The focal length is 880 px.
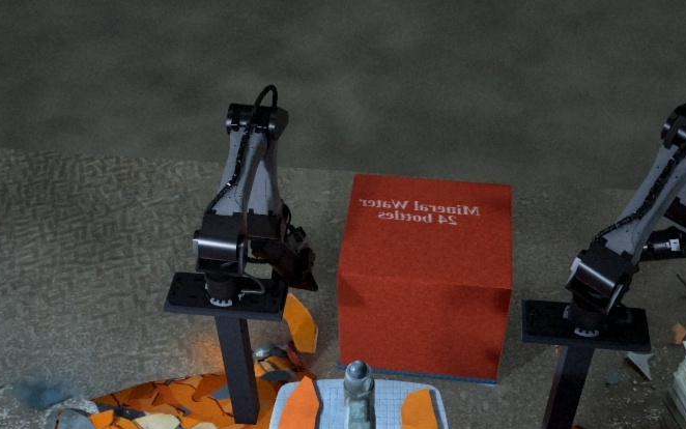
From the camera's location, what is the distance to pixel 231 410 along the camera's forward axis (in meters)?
1.854

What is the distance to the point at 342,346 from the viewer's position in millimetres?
1890

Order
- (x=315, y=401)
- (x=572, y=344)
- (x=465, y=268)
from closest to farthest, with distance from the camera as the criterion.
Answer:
(x=315, y=401) < (x=572, y=344) < (x=465, y=268)

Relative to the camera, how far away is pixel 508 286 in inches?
66.84

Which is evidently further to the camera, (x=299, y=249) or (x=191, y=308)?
(x=299, y=249)

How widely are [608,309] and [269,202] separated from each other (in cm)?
68.4

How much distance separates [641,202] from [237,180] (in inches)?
26.42

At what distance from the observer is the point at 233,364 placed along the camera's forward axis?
5.504 ft

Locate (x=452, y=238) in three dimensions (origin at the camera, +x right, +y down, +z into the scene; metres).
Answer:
(0.221, 0.049, 1.790)

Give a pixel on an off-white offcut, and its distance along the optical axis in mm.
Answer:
(151, 424), 1838 mm

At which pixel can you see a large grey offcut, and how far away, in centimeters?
(66, 428), 184.0 centimeters

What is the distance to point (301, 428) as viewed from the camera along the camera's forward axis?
1238mm

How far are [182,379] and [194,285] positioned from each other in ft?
1.449

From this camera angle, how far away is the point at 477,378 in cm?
191.3

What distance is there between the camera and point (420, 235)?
1.797 meters

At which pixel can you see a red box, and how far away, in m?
(440, 299), 1.741 m

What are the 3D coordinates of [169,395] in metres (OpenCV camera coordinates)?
(-0.373, 0.389, 1.897)

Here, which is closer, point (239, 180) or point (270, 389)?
point (239, 180)

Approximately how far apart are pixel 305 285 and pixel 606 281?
0.724 metres

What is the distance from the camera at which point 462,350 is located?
184.6cm
